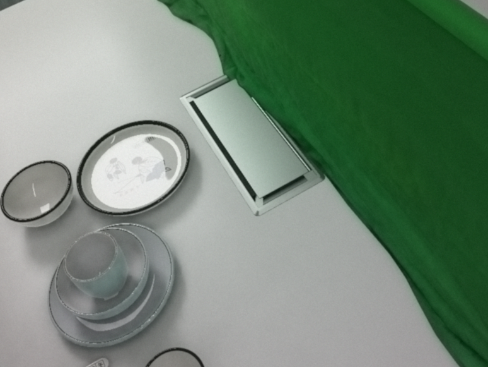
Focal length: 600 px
| the white plate at column 116, row 180 measured width (mm) | 187 |
| width across the light blue cup at column 99, row 252 (mm) | 89 |
| lens-to-metal hatch at column 265, row 148 distance (mm) | 944 |
